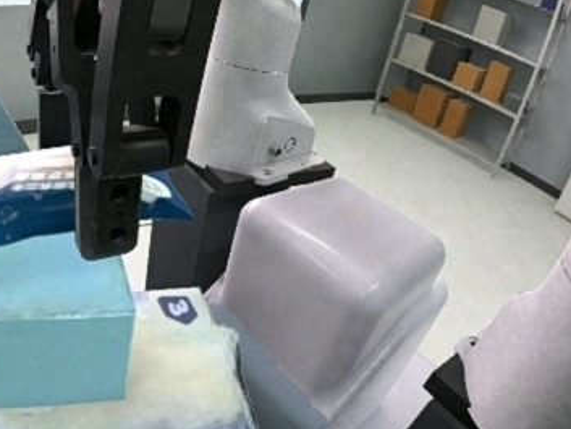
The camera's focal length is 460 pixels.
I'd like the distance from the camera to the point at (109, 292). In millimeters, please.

~180 mm

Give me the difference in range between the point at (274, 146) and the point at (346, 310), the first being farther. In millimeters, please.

~158 mm

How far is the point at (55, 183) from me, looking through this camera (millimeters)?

~154 mm

